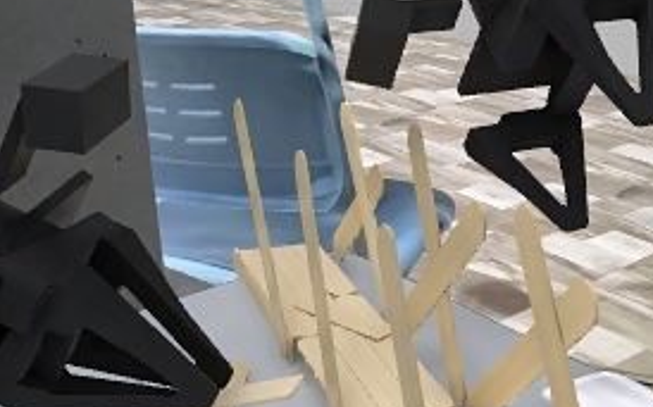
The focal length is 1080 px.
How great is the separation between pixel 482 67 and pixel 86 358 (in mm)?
246

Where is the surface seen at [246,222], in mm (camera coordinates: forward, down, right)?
(1579, 27, -111)

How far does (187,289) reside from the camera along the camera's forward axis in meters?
1.232

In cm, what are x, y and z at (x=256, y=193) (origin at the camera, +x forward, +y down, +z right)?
(61.2, -0.5, -3.8)

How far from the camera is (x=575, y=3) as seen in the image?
0.479 meters

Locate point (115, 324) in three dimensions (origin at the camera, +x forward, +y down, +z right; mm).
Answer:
(432, 47, -79)

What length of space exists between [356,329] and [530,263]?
18.4 centimetres

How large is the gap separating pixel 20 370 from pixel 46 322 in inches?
1.02

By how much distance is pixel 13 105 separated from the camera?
795mm

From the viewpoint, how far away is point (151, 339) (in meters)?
0.439

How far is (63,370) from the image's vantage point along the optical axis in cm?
45.8

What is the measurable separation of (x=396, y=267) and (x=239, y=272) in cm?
31.3

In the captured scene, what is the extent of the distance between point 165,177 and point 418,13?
0.805 metres

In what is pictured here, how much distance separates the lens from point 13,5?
2.538 ft

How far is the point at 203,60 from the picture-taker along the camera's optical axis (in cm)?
118.7

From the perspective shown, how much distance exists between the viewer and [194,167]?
1283 mm

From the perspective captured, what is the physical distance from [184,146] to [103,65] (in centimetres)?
84.5

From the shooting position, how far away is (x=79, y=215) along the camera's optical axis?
834 millimetres
